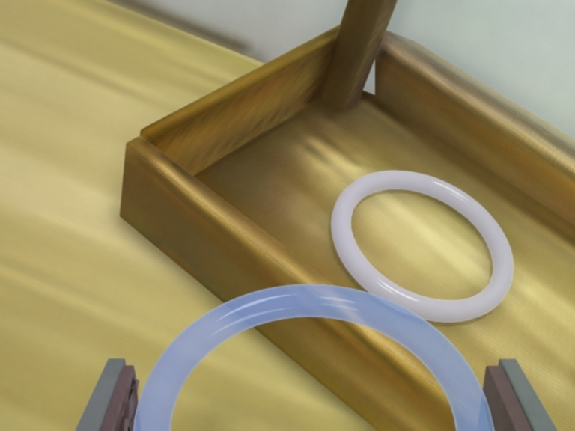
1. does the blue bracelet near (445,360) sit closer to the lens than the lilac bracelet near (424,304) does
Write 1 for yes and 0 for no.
1
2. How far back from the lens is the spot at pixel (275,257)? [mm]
208
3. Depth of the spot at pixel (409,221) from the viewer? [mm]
278
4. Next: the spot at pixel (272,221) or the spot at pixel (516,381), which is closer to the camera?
spot at pixel (516,381)
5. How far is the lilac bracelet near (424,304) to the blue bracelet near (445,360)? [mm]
92
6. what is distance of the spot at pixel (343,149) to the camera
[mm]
299
